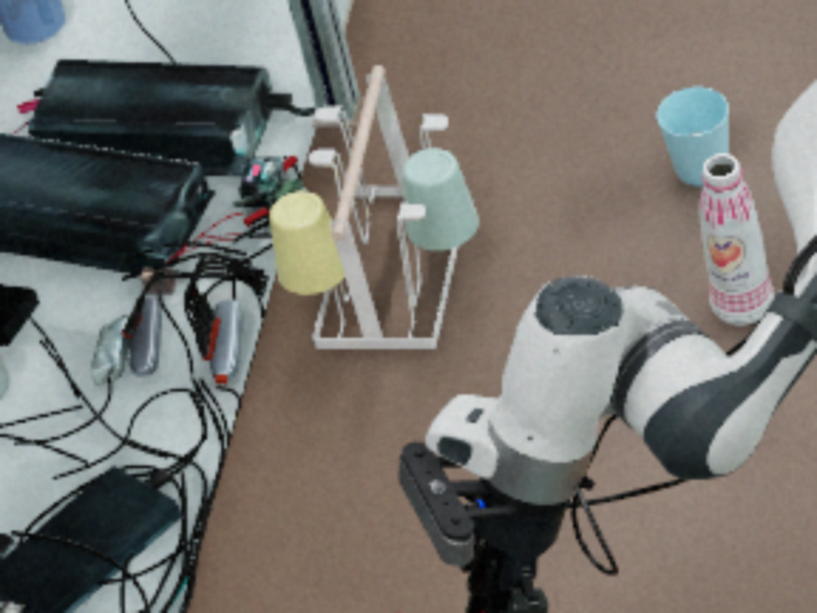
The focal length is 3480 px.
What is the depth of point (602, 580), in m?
3.420
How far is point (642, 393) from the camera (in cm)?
279.7
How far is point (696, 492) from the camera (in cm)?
347.6
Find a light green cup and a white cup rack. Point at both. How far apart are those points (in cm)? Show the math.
Light green cup: at (449, 208), depth ≈ 359.1 cm
White cup rack: at (395, 143), depth ≈ 371.9 cm
Offset in the image plane ≈ 11.2 cm
Depth offset = 371.9 − 359.1 = 12.8 cm
Total distance = √(offset in the image plane² + depth offset²) = √(11.2² + 12.8²) = 17.0 cm
